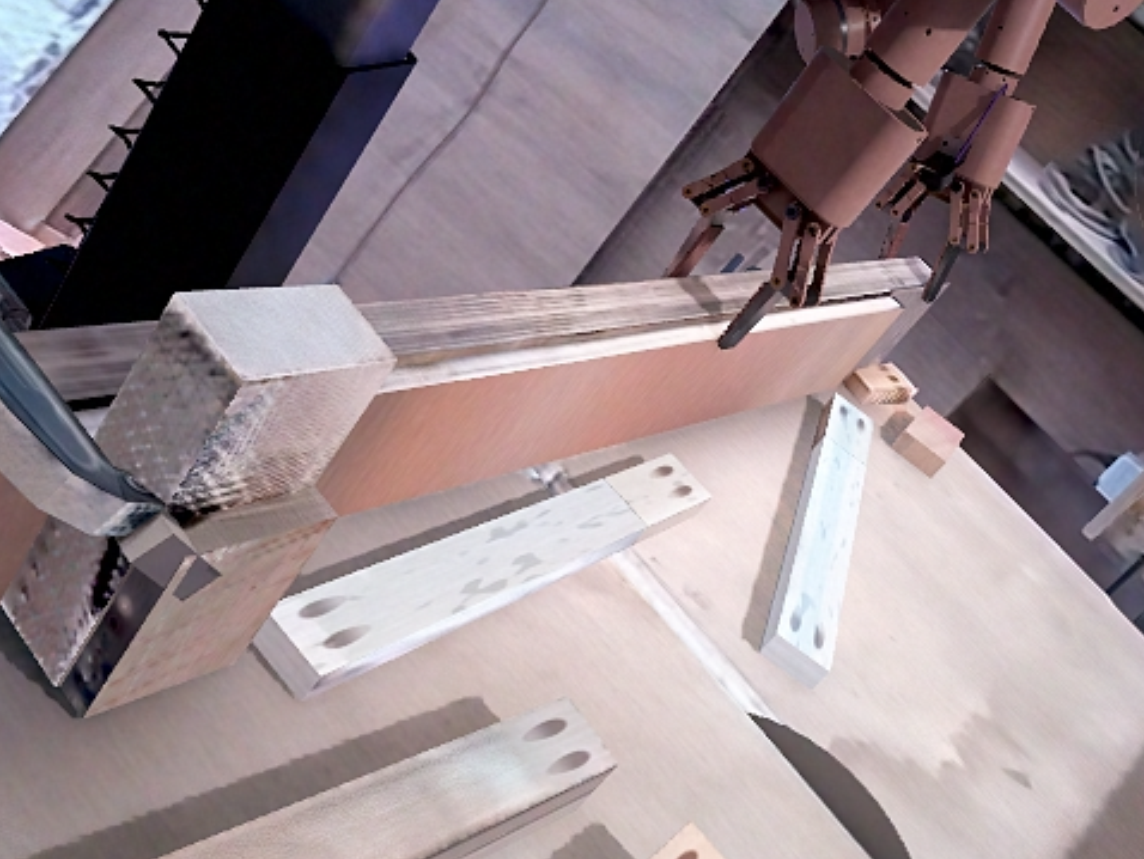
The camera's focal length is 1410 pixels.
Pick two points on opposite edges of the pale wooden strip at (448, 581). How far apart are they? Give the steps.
True span ≈ 4.8 cm
Opposite edges: (430, 543), (468, 623)
Apparent span = √((468 − 430)² + (623 − 543)²) = 89 px
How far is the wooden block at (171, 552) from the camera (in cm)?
56.7
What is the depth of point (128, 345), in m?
0.589
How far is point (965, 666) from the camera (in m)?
1.056
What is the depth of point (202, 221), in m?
1.252
